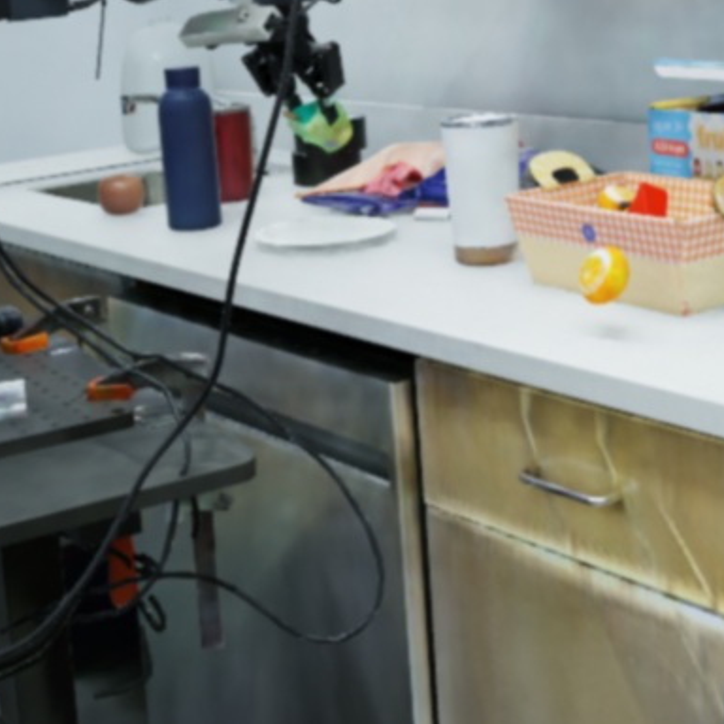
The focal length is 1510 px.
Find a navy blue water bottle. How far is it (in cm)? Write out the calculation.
Location: (181, 157)
Edges: (183, 90), (196, 229)
Size in the image = √((196 − 183)² + (229 − 90)²) = 140 px
Physical size ≈ 18.5 cm
Distance from the camera = focal length × physical size / size in the image = 1510 × 18.5 / 140 = 199.5 cm
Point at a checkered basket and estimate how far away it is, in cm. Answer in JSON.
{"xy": [545, 223], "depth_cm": 155.0}
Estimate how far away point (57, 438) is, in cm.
117.8
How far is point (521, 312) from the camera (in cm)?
149.5
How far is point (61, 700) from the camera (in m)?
1.328
